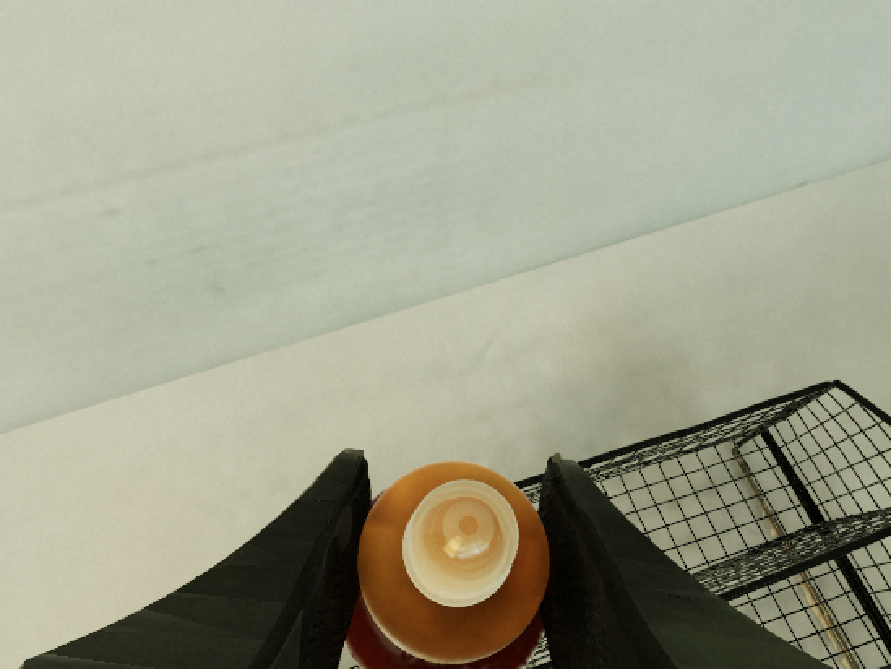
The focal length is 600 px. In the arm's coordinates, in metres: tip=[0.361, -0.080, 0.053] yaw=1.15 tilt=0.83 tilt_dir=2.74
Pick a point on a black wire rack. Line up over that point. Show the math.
Black wire rack: pixel (836, 635)
Where the gripper would land: (452, 498)
Error right in the picture: about 0.238 m
Error up in the picture: about -0.017 m
Picture right, in the arm's axes = (cos(yaw), sin(yaw)) = (cos(1.15), sin(1.15)) = (0.408, 0.913)
Picture up, in the arm's axes = (-sin(yaw), cos(yaw)) = (-0.913, 0.408)
Move = error right * picture right + error up * picture up = 0.238 * (0.408, 0.913) + (-0.017) * (-0.913, 0.408) = (0.113, 0.210) m
Goal = tip + move = (0.361, -0.080) + (0.113, 0.210) = (0.474, 0.130) m
Distance to move = sqrt(0.113^2 + 0.210^2) = 0.238 m
Lined up already (within 0.02 m)? 0.238 >= 0.02, so no
